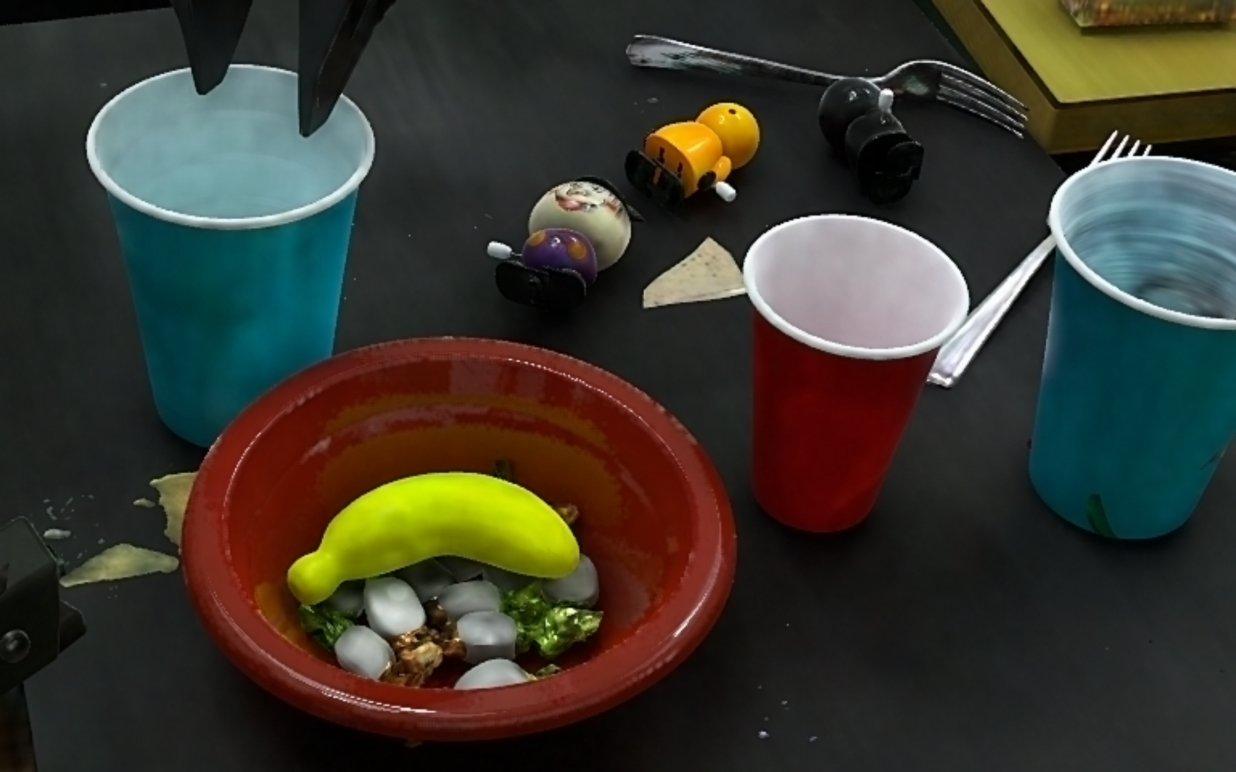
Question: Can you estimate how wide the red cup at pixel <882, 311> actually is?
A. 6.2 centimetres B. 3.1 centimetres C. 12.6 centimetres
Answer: A

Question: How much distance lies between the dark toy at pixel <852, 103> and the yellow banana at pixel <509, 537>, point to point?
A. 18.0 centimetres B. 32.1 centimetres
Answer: B

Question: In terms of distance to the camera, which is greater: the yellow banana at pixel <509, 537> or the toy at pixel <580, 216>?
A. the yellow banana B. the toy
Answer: B

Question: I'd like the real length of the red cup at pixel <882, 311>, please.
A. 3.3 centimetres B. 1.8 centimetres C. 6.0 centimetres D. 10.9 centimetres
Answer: D

